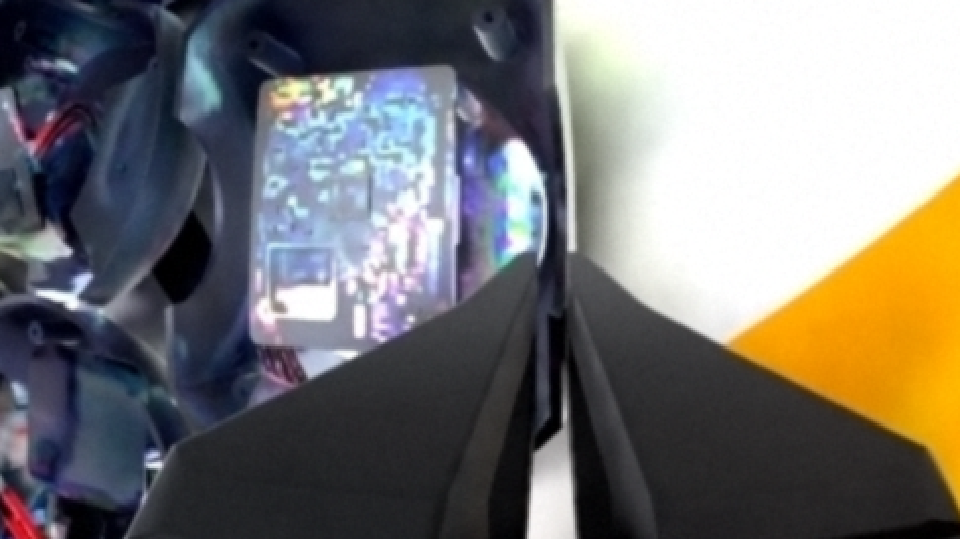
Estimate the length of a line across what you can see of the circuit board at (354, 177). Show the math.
Physical size ≈ 5.1 cm
Endpoints: (354, 70), (354, 352)
Size in pixels = 352 - 70 = 282 px
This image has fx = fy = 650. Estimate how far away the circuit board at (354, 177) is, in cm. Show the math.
Distance = focal length · physical size / size in pixels = 650 · 5.1 / 282 = 11.8 cm
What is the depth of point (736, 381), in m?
0.048
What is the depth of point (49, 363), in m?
0.105
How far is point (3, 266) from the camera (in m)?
0.169
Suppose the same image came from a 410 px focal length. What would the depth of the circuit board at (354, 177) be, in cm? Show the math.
Distance = focal length · physical size / size in pixels = 410 · 5.1 / 282 = 7.4 cm
